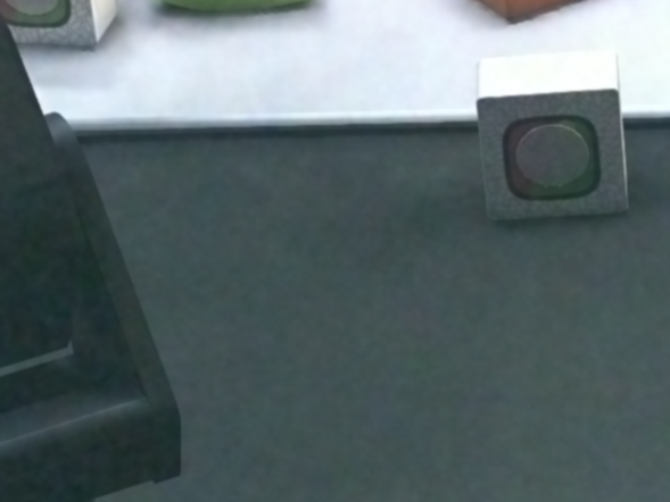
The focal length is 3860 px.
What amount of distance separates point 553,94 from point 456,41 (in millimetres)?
100

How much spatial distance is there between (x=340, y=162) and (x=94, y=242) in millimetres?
293

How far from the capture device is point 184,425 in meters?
0.934

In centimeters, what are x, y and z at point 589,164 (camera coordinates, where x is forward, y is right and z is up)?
(98.9, 6.5, 2.2)

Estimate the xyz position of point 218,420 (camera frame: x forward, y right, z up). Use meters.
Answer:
(0.934, -0.028, -0.041)

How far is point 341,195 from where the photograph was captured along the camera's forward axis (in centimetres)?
102.1

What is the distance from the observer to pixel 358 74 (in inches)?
41.91

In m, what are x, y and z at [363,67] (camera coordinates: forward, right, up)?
(1.068, 0.008, 0.051)

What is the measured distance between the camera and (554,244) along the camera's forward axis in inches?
38.89

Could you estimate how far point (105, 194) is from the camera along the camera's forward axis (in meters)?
1.034

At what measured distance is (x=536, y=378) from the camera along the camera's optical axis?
36.83 inches

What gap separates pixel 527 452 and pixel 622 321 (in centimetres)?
5.9

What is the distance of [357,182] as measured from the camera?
1026mm

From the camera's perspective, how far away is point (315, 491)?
904 millimetres

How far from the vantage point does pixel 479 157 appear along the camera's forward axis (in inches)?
40.56
